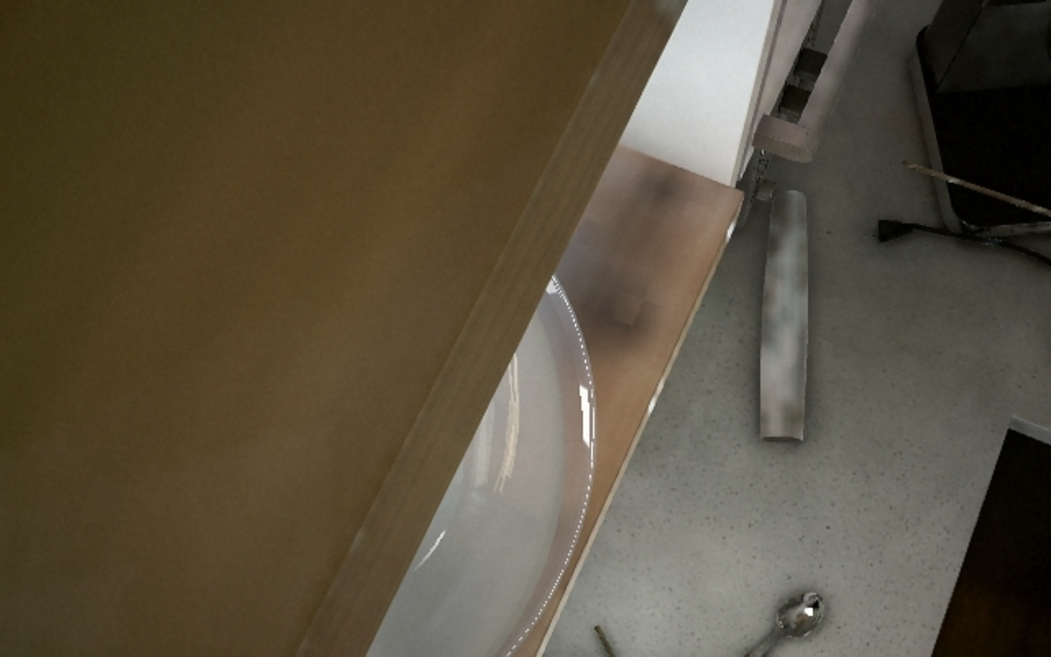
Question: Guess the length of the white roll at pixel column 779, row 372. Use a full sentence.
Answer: The longest measurement of the white roll at pixel column 779, row 372 is around 28 cm.

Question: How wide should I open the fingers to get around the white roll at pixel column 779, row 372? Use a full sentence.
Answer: For the white roll at pixel column 779, row 372, the width is 5 cm.

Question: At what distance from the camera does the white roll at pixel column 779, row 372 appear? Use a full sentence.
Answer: Seen from the camera, the white roll at pixel column 779, row 372 lies at a depth of 99 cm.

